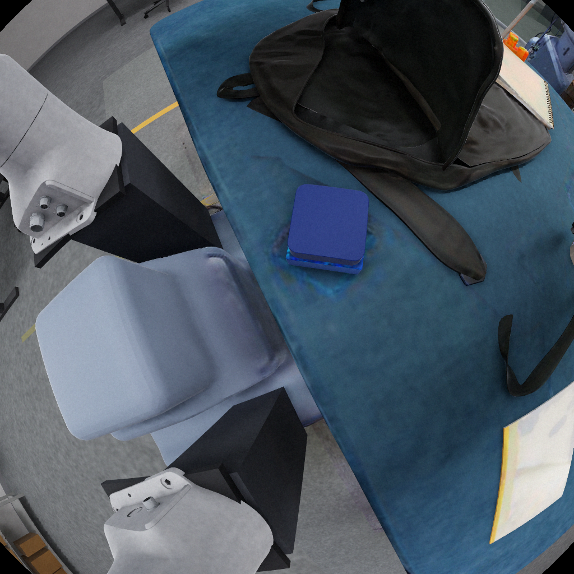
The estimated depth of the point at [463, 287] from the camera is 21.7 cm.
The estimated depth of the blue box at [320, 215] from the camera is 19.9 cm.
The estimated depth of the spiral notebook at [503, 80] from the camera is 20.7 cm.
